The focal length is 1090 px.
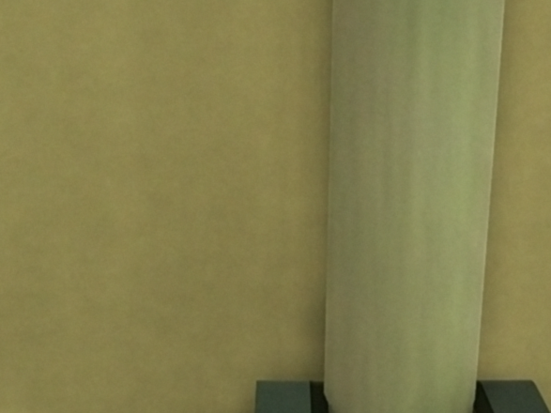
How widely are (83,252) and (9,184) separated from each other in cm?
1.1

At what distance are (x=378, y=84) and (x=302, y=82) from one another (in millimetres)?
28

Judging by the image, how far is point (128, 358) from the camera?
12.2cm

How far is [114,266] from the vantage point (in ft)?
0.388

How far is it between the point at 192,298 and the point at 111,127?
2.1 centimetres

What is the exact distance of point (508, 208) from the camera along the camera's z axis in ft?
0.384

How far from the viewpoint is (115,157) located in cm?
11.4

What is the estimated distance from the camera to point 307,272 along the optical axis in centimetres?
11.9

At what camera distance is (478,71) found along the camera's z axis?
85mm

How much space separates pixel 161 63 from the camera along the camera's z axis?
0.365 ft

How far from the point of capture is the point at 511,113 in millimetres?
114

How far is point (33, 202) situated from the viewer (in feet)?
0.380

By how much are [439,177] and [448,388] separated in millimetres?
19

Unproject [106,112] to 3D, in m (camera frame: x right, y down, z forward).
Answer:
(-0.018, -0.010, 0.113)

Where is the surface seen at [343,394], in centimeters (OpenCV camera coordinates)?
(0.6, 1.7, 9.6)

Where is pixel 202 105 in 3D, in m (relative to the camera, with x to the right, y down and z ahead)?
(-0.008, -0.010, 0.113)

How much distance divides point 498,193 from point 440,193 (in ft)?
0.102

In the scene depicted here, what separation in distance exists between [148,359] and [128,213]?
17 mm
